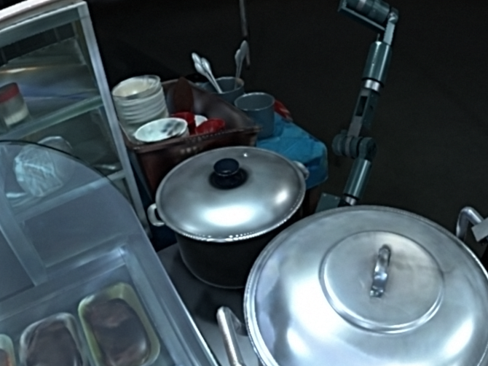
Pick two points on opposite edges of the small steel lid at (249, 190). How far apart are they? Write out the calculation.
True size ~ 33.8 cm
Endpoints: (155, 206), (305, 181)
Apparent size = sqrt((305 - 155)**2 + (206 - 181)**2) = 152 px
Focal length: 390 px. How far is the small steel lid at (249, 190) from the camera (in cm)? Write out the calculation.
Distance = focal length * true size / apparent size = 390 * 33.8 / 152 = 86.7 cm
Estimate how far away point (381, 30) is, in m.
0.769
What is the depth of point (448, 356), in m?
0.377
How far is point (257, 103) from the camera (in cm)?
137.6
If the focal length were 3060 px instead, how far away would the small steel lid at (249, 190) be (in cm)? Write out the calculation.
Distance = focal length * true size / apparent size = 3060 * 33.8 / 152 = 680.4 cm
